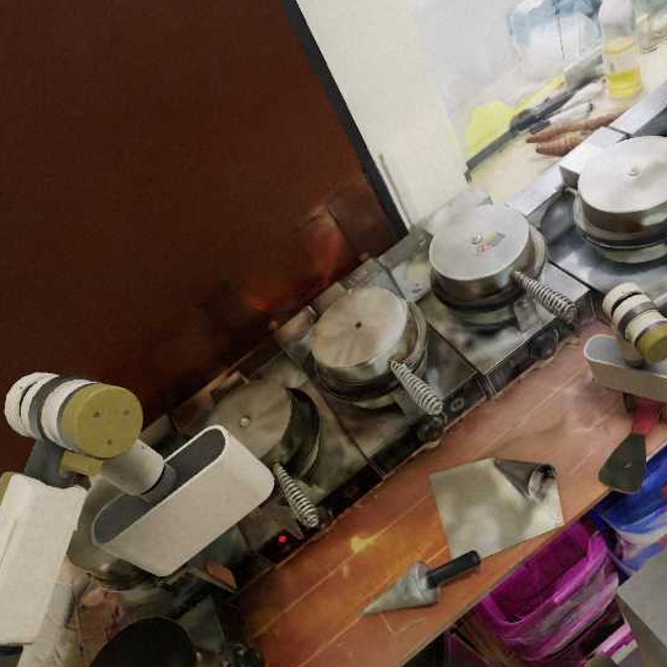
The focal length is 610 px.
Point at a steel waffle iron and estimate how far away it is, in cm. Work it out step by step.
Position in the image: (487, 316)
Opposite edges: (429, 218), (551, 357)
Apparent size = √((551 − 429)² + (357 − 218)²) = 185 px
Actual size ≈ 34.3 cm
Depth = focal length × actual size ÷ apparent size = 610 × 34.3 ÷ 185 = 113.1 cm
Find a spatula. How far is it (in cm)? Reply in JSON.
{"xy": [628, 463], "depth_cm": 98.9}
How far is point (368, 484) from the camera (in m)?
1.12
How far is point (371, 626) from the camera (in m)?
1.01
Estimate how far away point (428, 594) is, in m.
0.95
